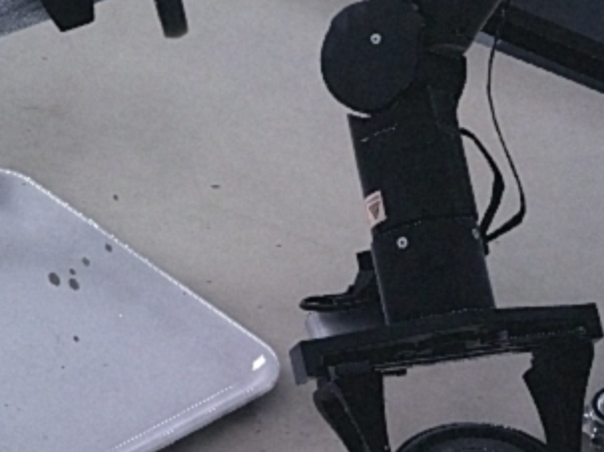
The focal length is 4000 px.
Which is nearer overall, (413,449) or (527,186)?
(413,449)

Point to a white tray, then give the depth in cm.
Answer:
[172,369], 218.6 cm

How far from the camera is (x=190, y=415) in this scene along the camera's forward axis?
84.71 inches

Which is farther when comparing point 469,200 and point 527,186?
point 527,186

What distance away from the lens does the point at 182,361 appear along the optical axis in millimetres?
2193

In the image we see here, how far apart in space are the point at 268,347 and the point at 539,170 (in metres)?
0.26

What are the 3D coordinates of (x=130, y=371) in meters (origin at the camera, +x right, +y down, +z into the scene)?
(-0.093, 0.079, 2.183)

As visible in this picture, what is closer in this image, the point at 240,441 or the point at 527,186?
the point at 240,441

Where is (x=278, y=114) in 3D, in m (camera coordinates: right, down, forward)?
(-0.014, -0.067, 2.403)

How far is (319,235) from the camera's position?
2.30 m

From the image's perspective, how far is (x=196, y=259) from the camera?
227.8 centimetres

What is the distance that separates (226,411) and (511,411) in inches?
6.24

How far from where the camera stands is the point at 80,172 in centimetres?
234.3

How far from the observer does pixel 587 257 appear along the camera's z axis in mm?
2300

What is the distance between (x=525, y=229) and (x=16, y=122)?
312 millimetres

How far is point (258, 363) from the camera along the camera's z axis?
2.19 metres

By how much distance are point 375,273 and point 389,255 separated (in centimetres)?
3.5

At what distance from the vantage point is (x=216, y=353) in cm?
219.9
